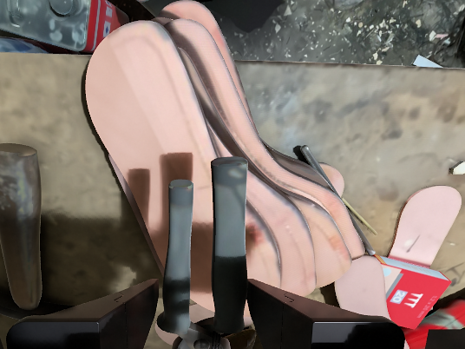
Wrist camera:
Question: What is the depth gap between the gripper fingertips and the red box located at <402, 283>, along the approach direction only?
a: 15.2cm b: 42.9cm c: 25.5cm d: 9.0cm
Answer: d

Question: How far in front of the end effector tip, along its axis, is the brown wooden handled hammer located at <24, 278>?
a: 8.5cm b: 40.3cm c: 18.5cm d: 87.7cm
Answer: a

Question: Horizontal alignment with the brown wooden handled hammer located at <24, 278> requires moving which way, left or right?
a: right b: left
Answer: b

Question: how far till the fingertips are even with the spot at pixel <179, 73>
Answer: 1.8cm

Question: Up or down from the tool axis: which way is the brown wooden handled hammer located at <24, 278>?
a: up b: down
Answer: b

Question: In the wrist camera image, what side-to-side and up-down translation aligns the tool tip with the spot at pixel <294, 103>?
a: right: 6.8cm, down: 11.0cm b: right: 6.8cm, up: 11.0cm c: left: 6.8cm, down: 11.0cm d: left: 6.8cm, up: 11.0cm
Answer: b

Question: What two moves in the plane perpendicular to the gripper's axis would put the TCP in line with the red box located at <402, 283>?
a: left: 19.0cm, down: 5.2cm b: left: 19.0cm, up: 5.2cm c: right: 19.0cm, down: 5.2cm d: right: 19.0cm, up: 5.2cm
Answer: c

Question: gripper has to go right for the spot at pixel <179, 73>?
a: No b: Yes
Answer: a

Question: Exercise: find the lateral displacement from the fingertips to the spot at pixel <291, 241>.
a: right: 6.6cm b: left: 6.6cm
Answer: a

